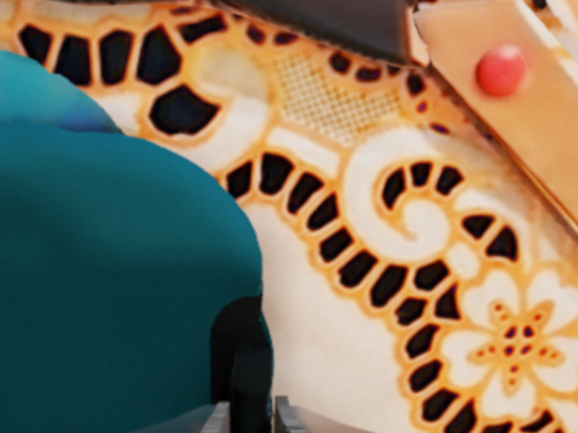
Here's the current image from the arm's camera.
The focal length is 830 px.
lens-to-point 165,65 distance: 178mm
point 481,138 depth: 183mm
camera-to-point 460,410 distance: 200mm
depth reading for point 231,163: 182mm
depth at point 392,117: 181mm
